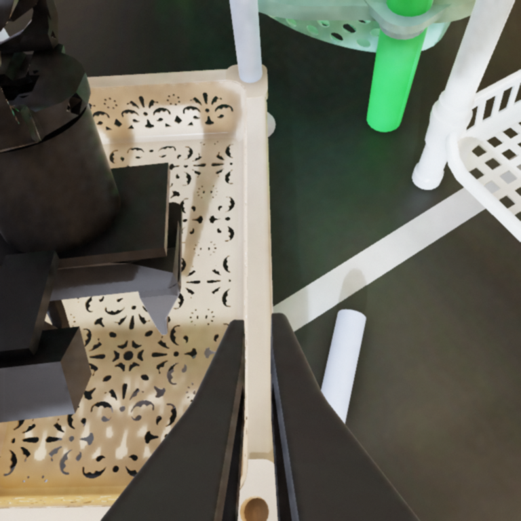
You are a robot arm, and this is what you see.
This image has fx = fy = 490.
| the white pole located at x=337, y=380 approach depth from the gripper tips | 9.5 cm |
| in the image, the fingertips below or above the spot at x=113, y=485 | above |
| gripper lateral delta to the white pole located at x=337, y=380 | 4.8 cm right |
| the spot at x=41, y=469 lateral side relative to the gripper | left |
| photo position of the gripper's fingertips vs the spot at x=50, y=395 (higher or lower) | higher |
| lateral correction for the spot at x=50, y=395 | 7.2 cm left |
